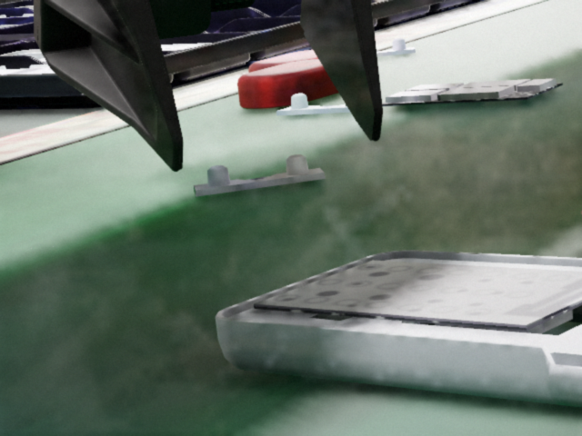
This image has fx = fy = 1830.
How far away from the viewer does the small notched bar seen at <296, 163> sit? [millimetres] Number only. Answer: 571
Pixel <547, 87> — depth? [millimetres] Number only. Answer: 719
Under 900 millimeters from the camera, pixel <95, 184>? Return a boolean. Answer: true
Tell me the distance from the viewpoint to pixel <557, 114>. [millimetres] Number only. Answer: 660
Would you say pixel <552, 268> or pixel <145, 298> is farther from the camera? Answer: pixel <145, 298>
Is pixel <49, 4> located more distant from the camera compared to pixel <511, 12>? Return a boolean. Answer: false
